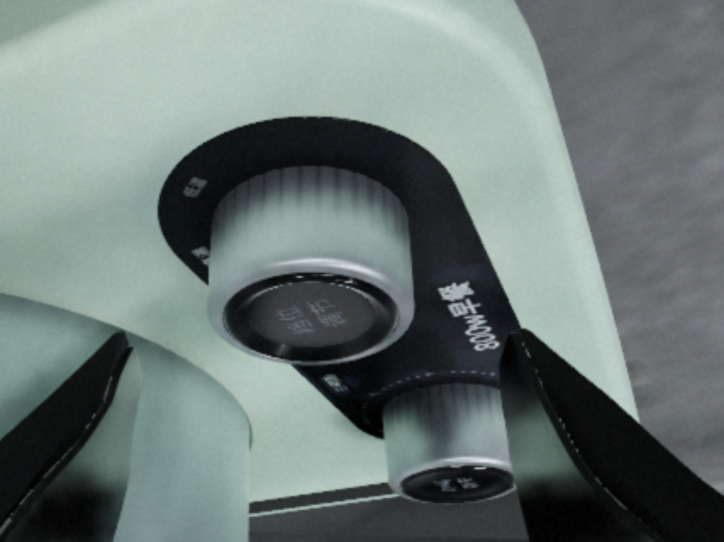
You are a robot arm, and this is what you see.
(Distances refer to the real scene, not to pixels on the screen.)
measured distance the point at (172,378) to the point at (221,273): 6 cm
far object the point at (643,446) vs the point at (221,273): the point at (221,273)
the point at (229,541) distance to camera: 17 cm
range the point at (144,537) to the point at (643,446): 9 cm
